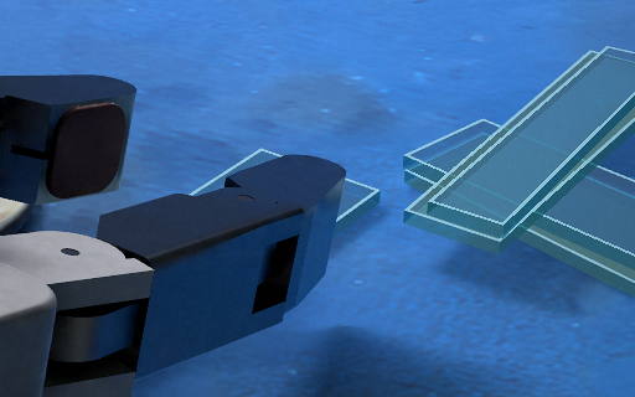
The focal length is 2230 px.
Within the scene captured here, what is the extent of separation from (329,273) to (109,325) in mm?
166

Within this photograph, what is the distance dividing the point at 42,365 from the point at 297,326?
0.17m

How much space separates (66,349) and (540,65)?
1.136ft

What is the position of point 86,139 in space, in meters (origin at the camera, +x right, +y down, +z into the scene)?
(-0.072, -0.018, 0.696)

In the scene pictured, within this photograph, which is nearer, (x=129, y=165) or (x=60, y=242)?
(x=60, y=242)

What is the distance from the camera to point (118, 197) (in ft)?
2.48

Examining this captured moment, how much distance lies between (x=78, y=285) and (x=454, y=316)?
0.603ft

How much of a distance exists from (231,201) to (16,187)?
0.10 m

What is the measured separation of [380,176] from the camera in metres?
0.77

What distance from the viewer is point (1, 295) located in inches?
20.44

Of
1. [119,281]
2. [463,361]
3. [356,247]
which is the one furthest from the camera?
[356,247]

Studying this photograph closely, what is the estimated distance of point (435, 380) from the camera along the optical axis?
2.186 feet

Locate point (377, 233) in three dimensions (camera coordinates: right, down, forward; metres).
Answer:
(0.020, 0.012, 0.740)

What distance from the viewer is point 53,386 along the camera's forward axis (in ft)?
1.81

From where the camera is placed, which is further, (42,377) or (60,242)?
(60,242)

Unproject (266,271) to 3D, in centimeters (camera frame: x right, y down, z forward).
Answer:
(-1.5, 2.1, 63.7)

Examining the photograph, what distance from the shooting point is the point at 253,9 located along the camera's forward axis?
0.89m

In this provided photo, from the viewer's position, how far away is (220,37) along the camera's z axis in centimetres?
86.7

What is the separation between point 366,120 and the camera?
0.81 meters

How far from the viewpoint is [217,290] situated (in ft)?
1.97

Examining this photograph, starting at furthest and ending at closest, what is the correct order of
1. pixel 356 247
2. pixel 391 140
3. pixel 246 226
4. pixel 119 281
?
1. pixel 391 140
2. pixel 356 247
3. pixel 246 226
4. pixel 119 281

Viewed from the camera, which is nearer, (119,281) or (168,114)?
(119,281)
